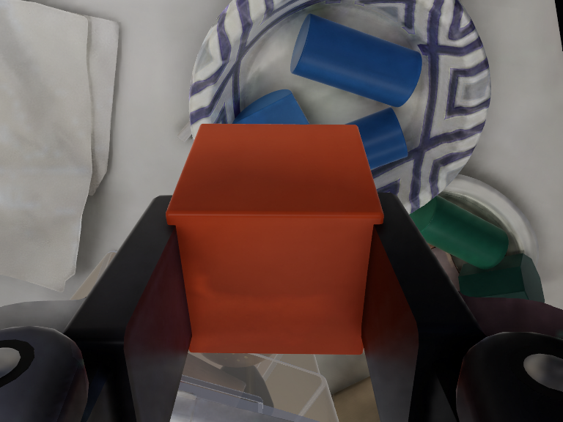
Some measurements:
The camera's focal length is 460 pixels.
how far away is the orange-red block @ (296, 206) from the camera in this shot
Give it in millimetres.

About 62 millimetres.

how far away is the spot at (165, 210) from the camera in this shot
Give it in millimetres.

About 67 millimetres.

how far away is the spot at (311, 351) from the camera in this shot
Give it in millimetres.

About 77 millimetres.

